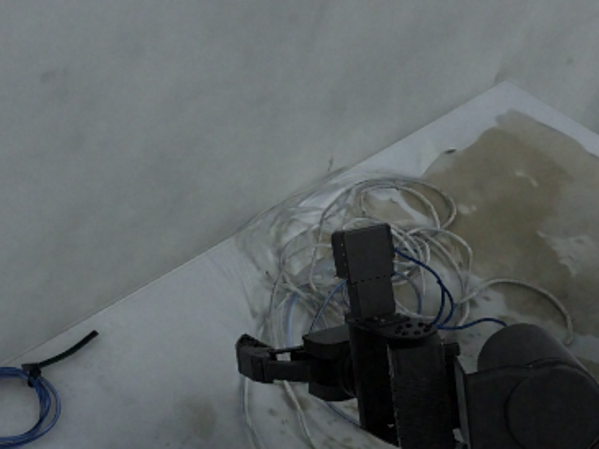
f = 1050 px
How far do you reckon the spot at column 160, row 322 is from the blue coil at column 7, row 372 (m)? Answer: 0.21 m or so.
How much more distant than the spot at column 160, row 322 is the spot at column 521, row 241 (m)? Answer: 0.23 m more distance.
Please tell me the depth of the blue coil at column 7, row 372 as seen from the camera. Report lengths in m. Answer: The camera is 1.24 m from the blue coil at column 7, row 372.
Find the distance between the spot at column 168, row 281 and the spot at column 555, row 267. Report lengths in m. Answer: Around 0.57 m, point to point.
